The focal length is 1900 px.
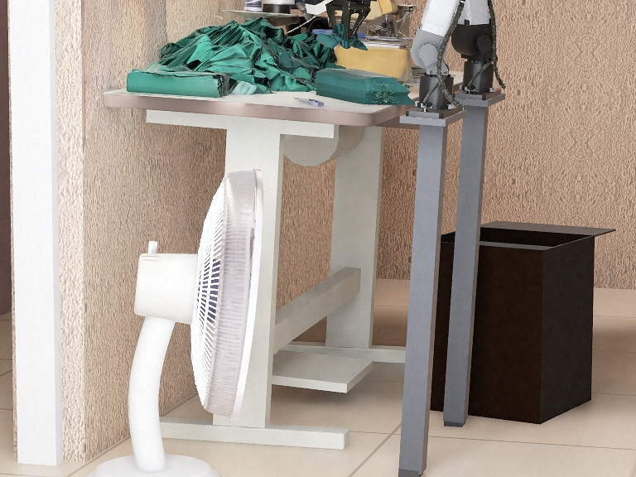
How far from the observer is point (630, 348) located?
16.078 feet

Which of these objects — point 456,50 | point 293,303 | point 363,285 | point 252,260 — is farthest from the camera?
point 363,285

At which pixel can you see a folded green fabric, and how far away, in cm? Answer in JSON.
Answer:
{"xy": [361, 75], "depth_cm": 374.4}

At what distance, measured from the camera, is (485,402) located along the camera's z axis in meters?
4.108

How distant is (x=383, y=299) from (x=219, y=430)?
1.827 meters

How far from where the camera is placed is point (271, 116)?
11.803ft

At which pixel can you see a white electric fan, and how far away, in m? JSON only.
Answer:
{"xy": [211, 285], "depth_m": 3.392}

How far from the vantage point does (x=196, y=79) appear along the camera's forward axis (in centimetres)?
369.2

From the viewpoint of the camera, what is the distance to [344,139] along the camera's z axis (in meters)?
4.439

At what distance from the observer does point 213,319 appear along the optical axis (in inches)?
128.16

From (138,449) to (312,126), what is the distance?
0.726 metres

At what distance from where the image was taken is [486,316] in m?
4.084

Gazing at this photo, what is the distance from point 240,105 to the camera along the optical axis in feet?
11.846

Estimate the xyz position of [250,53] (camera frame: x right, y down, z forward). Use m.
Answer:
(-0.139, -0.382, 3.927)

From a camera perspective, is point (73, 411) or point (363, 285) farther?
point (363, 285)

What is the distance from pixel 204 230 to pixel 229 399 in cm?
30.4

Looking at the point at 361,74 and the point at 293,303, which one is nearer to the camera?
the point at 361,74

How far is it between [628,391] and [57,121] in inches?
60.49

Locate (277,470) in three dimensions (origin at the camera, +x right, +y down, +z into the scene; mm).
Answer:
(-79, 447, 3660)
